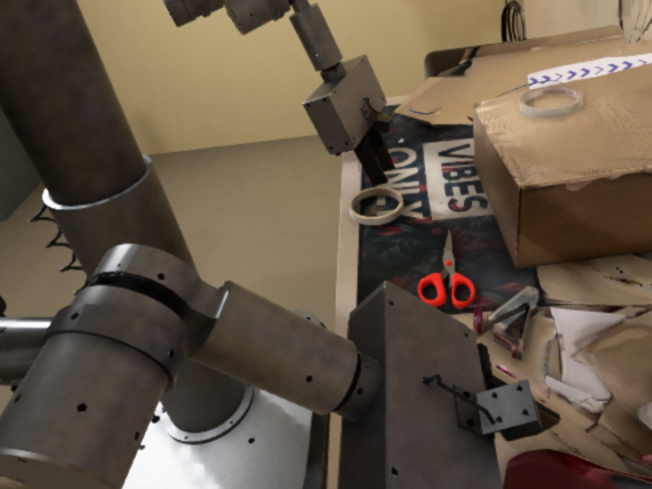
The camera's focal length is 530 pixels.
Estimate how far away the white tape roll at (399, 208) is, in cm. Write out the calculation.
Real span ≈ 8.6 cm
Edge pixels: (349, 210), (402, 202)
Span in pixels = sqrt((402 - 349)^2 + (210 - 202)^2) = 54 px
Distance from the camera = focal length * real span / span in pixels = 530 * 8.6 / 54 = 84.4 cm
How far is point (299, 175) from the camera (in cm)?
239.3
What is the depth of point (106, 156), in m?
0.726
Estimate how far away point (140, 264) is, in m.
0.246
